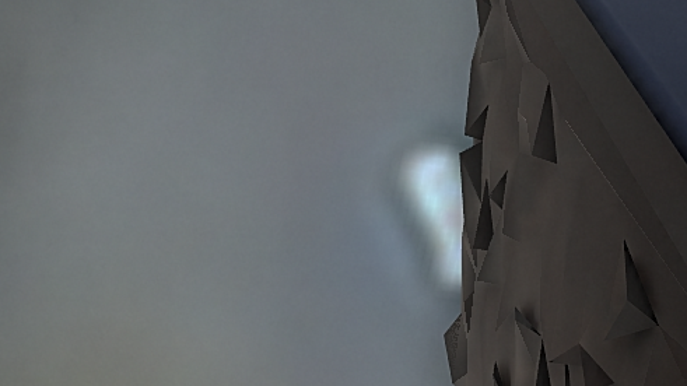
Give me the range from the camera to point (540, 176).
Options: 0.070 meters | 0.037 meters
0.070 meters
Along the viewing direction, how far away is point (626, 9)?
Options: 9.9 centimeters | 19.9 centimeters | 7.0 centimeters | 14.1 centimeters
7.0 centimeters
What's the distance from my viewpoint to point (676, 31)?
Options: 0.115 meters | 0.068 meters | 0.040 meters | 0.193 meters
0.068 meters
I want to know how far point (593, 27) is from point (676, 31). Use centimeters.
0.4 centimeters.
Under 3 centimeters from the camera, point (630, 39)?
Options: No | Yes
No
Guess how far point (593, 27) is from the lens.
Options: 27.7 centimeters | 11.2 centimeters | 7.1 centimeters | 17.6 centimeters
7.1 centimeters
